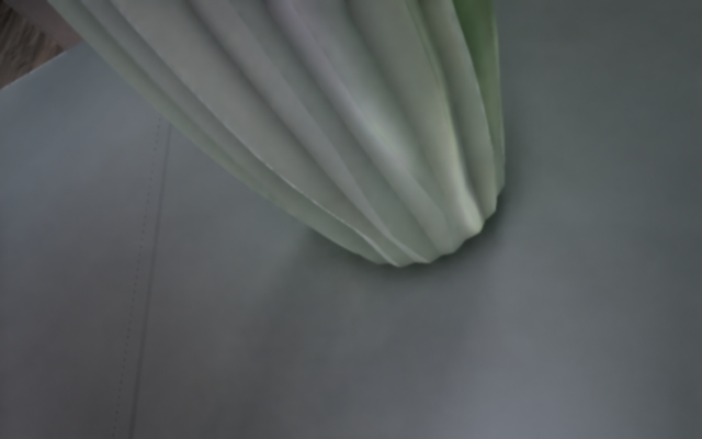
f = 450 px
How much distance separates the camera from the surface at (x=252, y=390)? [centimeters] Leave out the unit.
11.6
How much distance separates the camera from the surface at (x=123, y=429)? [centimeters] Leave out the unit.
12.8
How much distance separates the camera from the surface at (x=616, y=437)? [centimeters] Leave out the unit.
8.1
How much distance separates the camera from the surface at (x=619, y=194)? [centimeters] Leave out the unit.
9.9
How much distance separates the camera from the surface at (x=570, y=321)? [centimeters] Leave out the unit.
9.2
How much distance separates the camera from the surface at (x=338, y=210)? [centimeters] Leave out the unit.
7.8
